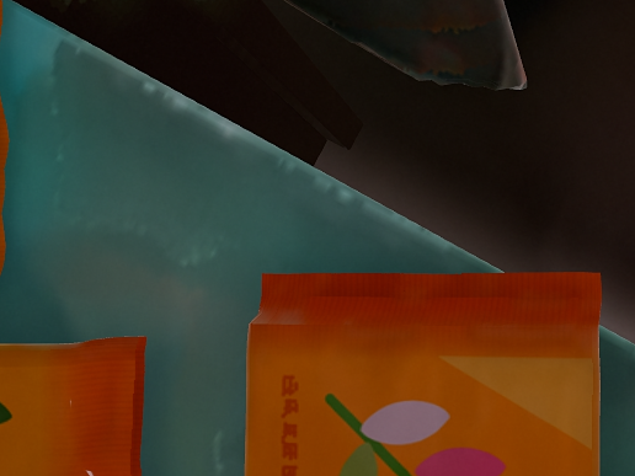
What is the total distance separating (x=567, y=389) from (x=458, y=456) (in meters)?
0.022

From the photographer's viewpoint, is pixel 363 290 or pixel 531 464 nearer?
pixel 531 464

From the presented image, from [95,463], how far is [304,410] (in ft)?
0.137

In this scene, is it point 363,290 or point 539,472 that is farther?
point 363,290

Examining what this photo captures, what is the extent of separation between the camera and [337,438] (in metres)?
0.175

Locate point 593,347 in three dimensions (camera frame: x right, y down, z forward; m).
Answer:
(0.048, 0.019, 0.169)

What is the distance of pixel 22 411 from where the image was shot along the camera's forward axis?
0.617ft

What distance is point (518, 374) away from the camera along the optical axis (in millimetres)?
169

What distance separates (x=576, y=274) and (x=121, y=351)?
8.6 cm

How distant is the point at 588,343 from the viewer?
0.552 ft

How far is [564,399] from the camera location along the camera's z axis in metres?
0.167

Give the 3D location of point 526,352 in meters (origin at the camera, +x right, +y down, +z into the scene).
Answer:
(0.036, 0.020, 0.169)

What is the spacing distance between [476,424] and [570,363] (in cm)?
1.9

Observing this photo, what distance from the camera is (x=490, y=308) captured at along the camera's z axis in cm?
17.9

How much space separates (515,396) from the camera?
169 millimetres

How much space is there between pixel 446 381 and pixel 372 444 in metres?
0.017

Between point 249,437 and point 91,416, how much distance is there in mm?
31

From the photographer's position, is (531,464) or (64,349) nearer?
(531,464)

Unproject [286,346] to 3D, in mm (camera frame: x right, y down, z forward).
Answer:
(-6, 19, 178)

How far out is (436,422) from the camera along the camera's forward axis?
0.564 ft

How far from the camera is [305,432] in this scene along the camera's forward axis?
0.578 feet
